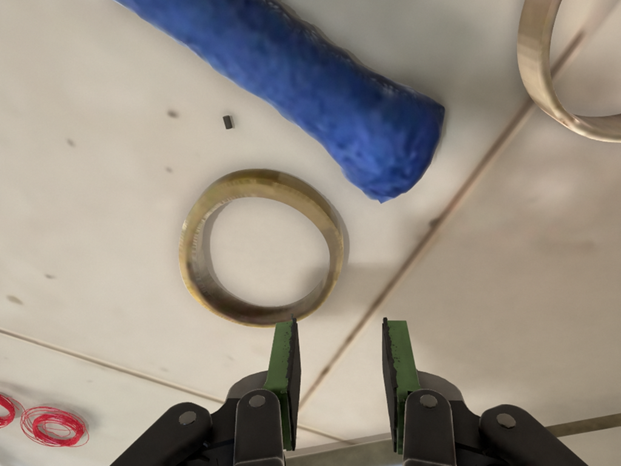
Query: How far is the beige tape roll near (540, 43) from me, looking through this camera? Reply in plain English.
Result: Close to 5.3 inches.
Query: So which is further, the olive-yellow tape roll near (203, 284) or pixel (396, 168)? Reply in plain English.
Result: Probably the olive-yellow tape roll near (203, 284).
Query: is the blue grip racket near (268, 57) more distant from the lens than the red string coil near (54, 441)
Result: no
Query: Estimate the true distance between the blue grip racket near (268, 57) and the olive-yellow tape roll near (203, 284). Reply in plain English.
Result: That's roughly 4.8 inches.
Query: Quick one: depth of pixel (416, 162)? Reply in plain English.
Result: The camera is 5.6 inches from pixel (416, 162).
Query: What's the camera depth reading for pixel (335, 126)? Reply in plain English.
Result: Roughly 5.7 inches from the viewpoint.
Query: Depth check: is pixel (390, 190) in front of pixel (33, 411) from the camera's point of view?
Result: yes
